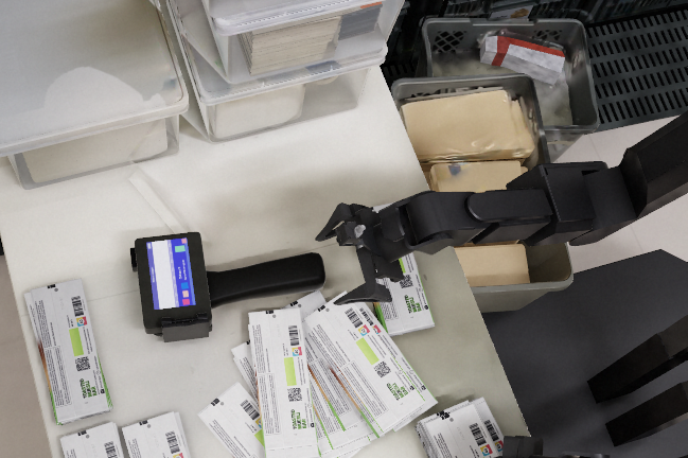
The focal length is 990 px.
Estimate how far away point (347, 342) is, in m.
1.50
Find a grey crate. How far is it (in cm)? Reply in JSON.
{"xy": [580, 65], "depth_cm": 235.8}
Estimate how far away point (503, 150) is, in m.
1.94
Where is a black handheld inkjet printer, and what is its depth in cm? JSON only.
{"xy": [164, 296], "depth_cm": 145.6}
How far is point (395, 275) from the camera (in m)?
1.39
